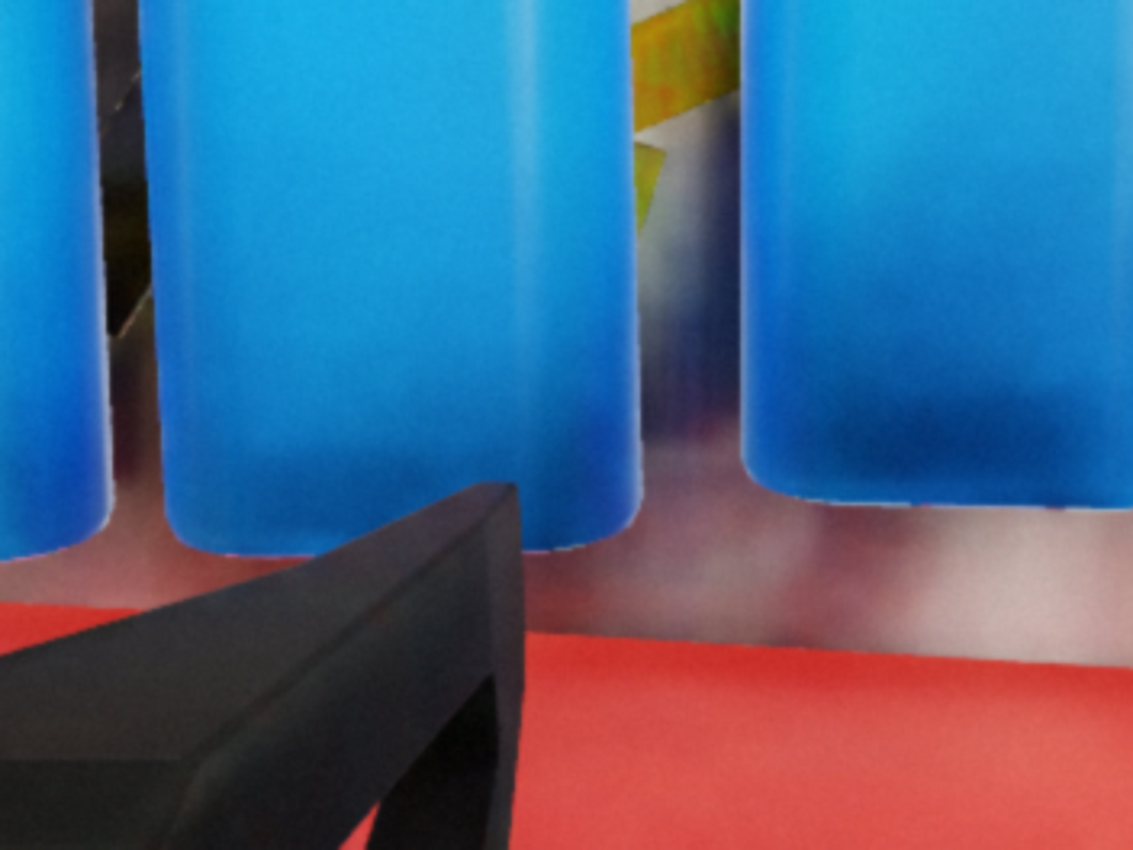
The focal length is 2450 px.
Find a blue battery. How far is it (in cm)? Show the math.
Pixel: (329, 230)
Endpoints: (138, 21), (630, 14)
Apparent size = sqrt((630 - 138)**2 + (21 - 14)**2) = 492 px
True size ~ 3.5 cm
Depth = focal length * true size / apparent size = 2450 * 3.5 / 492 = 17.4 cm
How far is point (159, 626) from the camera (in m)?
0.11
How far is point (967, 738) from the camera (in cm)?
19.0
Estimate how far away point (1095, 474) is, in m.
0.18
